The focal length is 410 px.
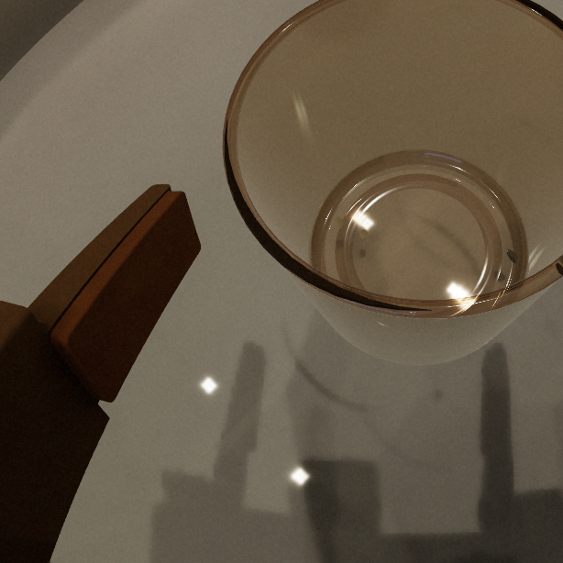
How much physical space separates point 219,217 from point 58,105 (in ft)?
0.511

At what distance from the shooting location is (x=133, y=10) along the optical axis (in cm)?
23.4

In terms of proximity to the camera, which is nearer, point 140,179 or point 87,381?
point 87,381

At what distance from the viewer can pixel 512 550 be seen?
0.356 feet

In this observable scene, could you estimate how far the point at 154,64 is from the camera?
8.20 inches

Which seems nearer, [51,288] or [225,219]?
[51,288]

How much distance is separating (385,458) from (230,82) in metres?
0.176

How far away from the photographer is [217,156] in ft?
0.581

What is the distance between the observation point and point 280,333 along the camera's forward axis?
0.493ft

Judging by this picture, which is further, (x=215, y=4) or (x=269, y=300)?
(x=215, y=4)

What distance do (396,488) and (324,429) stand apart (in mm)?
32

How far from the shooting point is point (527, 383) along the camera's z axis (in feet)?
0.394

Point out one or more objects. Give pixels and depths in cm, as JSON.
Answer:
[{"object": "drinking glass", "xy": [395, 125], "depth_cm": 12.1}]

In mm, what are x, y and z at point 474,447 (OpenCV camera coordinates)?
(59, 59, 121)

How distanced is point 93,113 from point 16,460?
22.1 centimetres

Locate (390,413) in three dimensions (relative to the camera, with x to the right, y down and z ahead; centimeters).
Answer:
(3.4, 4.6, 13.3)

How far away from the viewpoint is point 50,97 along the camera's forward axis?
0.760 feet

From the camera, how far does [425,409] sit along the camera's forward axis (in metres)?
0.129
